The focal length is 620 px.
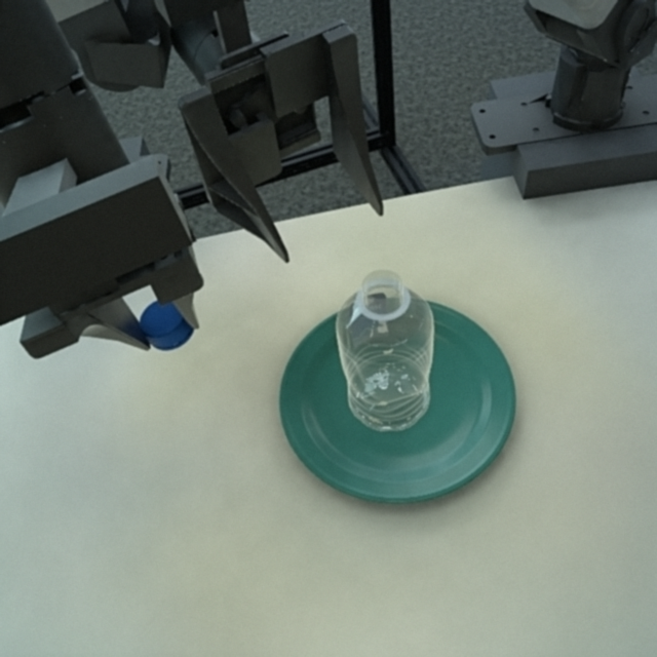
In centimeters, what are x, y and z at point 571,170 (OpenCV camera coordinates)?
(21.5, -13.9, 55.1)

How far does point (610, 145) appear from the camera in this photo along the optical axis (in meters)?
0.55

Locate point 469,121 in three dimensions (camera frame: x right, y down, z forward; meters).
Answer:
(0.411, -0.602, 1.813)

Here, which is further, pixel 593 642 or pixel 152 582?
pixel 152 582

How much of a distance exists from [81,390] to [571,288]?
16.07 inches

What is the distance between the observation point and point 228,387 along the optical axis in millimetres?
493

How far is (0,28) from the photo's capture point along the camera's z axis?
0.22 m

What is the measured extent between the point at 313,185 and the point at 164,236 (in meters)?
1.58

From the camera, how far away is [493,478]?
1.390 ft

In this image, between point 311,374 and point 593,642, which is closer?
point 593,642

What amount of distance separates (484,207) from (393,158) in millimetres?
1034

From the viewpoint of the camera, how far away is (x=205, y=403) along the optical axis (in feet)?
1.60

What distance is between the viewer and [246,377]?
1.629 feet

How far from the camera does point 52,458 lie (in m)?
0.47

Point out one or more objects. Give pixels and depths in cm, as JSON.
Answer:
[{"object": "clear bottle", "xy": [396, 380], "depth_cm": 38.7}]

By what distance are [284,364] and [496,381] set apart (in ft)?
0.54

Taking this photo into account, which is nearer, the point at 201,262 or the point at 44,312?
the point at 44,312

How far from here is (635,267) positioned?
514mm
